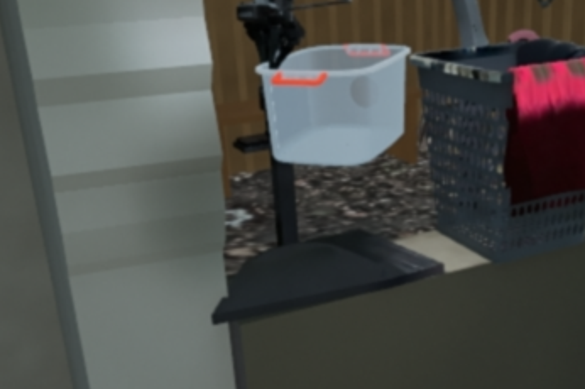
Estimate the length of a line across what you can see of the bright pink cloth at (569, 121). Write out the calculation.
True size ≈ 24.8 cm
Edge pixels: (569, 61), (569, 190)
Size in pixels = 190 - 61 = 129 px
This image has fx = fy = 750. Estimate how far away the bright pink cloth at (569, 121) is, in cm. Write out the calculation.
Depth = focal length · true size / size in pixels = 750 · 24.8 / 129 = 144.2 cm
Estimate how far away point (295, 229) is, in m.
1.851
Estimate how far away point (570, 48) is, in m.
1.573
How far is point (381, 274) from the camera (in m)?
1.432
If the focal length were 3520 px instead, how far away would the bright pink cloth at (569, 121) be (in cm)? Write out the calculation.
Depth = focal length · true size / size in pixels = 3520 · 24.8 / 129 = 676.7 cm
